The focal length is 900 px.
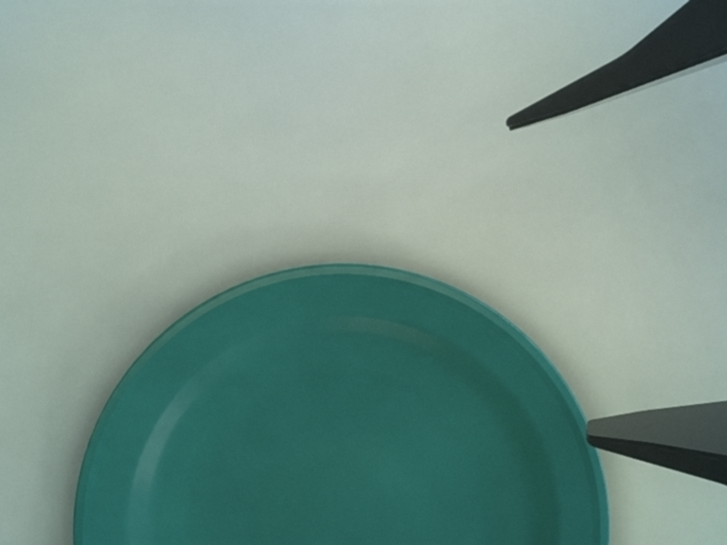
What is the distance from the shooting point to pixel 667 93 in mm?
306

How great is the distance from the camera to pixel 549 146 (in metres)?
0.30

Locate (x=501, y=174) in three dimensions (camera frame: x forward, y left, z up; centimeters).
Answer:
(30.4, -4.6, 3.3)

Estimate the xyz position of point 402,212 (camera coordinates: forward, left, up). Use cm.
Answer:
(30.2, -1.3, 2.0)

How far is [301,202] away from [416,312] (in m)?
0.05

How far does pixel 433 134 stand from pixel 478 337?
0.07 meters

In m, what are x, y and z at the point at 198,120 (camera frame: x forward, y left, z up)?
(0.298, 0.055, 0.050)

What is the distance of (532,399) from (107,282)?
14.4cm

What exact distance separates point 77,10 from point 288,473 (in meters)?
0.17

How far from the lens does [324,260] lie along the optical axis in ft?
0.99

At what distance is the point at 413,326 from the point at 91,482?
11.4cm

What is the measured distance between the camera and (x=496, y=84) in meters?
0.30

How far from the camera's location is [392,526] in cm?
30.1

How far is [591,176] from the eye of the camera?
12.02 inches

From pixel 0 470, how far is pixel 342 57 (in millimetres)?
178

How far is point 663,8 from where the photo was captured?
305 mm

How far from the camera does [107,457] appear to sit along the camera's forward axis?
285 millimetres

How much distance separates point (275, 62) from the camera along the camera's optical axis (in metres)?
0.30
